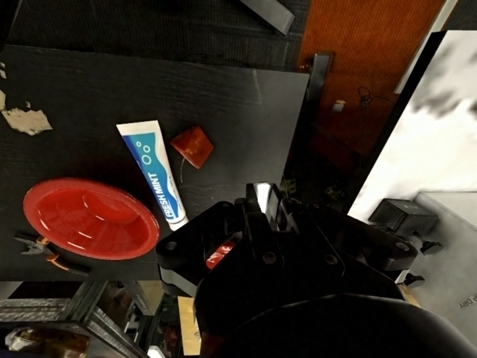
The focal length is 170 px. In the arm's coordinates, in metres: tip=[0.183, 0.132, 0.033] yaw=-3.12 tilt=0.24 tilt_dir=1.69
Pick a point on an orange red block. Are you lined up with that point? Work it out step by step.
Orange red block: at (200, 147)
Where the gripper would land: (250, 150)
Offset right in the image ~ -0.070 m
Offset up in the image ~ 0.013 m
Image right, in the arm's axes = (cos(yaw), sin(yaw)) = (cos(-3.12), sin(-3.12)) = (-1.000, -0.022)
Image up, in the arm's axes = (-sin(yaw), cos(yaw)) = (0.022, -1.000)
Move = offset right * image right + offset up * image up = -0.070 * (-1.000, -0.022) + 0.013 * (0.022, -1.000) = (0.070, -0.011) m
New position = tip + move = (0.183, 0.132) + (0.070, -0.011) = (0.253, 0.121) m
Length of the move = sqrt(0.070**2 + (-0.011)**2) = 0.071 m
Lined up (within 0.02 m)? 0.071 >= 0.02, so no
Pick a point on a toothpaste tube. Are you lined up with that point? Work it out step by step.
Toothpaste tube: at (169, 199)
Where the gripper would land: (250, 150)
Offset right in the image ~ -0.121 m
Offset up in the image ~ -0.071 m
Image right, in the arm's axes = (cos(yaw), sin(yaw)) = (cos(-3.12), sin(-3.12)) = (-1.000, -0.022)
Image up, in the arm's axes = (-sin(yaw), cos(yaw)) = (0.022, -1.000)
Move = offset right * image right + offset up * image up = -0.121 * (-1.000, -0.022) + (-0.071) * (0.022, -1.000) = (0.119, 0.074) m
New position = tip + move = (0.183, 0.132) + (0.119, 0.074) = (0.302, 0.206) m
Length of the move = sqrt(0.119**2 + 0.074**2) = 0.140 m
Lined up (within 0.02 m)? 0.140 >= 0.02, so no
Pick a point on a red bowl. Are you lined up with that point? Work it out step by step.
Red bowl: at (71, 219)
Where the gripper would land: (250, 150)
Offset right in the image ~ -0.291 m
Offset up in the image ~ -0.123 m
Image right, in the arm's axes = (cos(yaw), sin(yaw)) = (cos(-3.12), sin(-3.12)) = (-1.000, -0.022)
Image up, in the arm's axes = (-sin(yaw), cos(yaw)) = (0.022, -1.000)
Move = offset right * image right + offset up * image up = -0.291 * (-1.000, -0.022) + (-0.123) * (0.022, -1.000) = (0.288, 0.129) m
New position = tip + move = (0.183, 0.132) + (0.288, 0.129) = (0.471, 0.261) m
Length of the move = sqrt(0.288**2 + 0.129**2) = 0.316 m
Lined up (within 0.02 m)? 0.316 >= 0.02, so no
